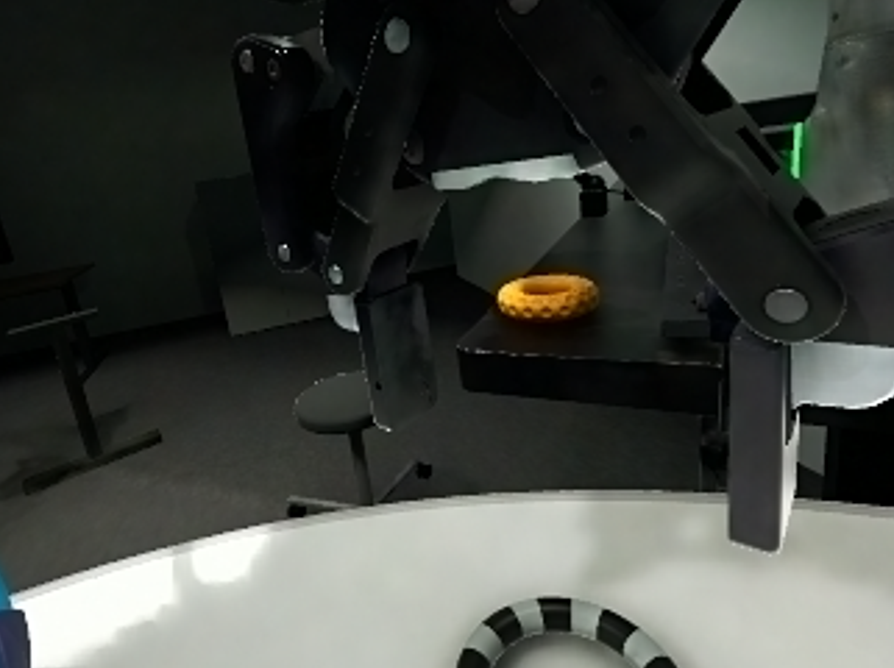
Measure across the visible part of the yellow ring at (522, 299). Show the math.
Physical span ≈ 8.3 cm
Edges: (499, 299), (598, 299)
Apparent span = 598 - 499 = 99 px
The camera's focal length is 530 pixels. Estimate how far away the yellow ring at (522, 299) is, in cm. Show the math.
Depth = focal length · physical span / apparent span = 530 · 8.3 / 99 = 44.4 cm
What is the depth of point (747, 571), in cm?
17.3
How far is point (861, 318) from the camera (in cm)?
7.1
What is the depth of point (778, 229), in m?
0.070
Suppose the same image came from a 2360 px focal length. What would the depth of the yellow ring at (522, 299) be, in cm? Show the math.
Depth = focal length · physical span / apparent span = 2360 · 8.3 / 99 = 197.9 cm
